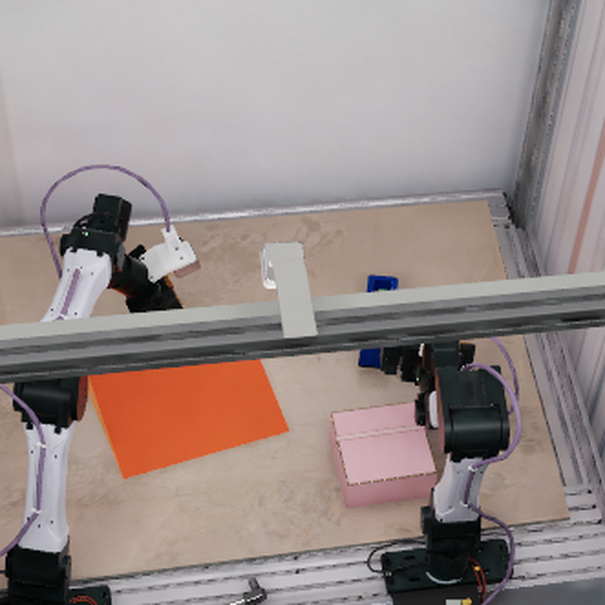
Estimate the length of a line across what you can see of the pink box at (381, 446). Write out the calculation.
Actual span ≈ 15.8 cm
Opposite edges: (375, 405), (389, 502)
Span in pixels = √((389 - 375)² + (502 - 405)²) = 98 px
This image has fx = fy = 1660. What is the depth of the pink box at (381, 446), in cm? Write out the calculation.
Depth = focal length · actual span / span in pixels = 1660 · 15.8 / 98 = 267.6 cm
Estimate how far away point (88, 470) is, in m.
2.634
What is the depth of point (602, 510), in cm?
271.7
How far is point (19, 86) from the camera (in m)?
2.722
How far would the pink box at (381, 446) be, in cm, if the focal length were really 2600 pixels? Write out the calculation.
Depth = focal length · actual span / span in pixels = 2600 · 15.8 / 98 = 419.2 cm
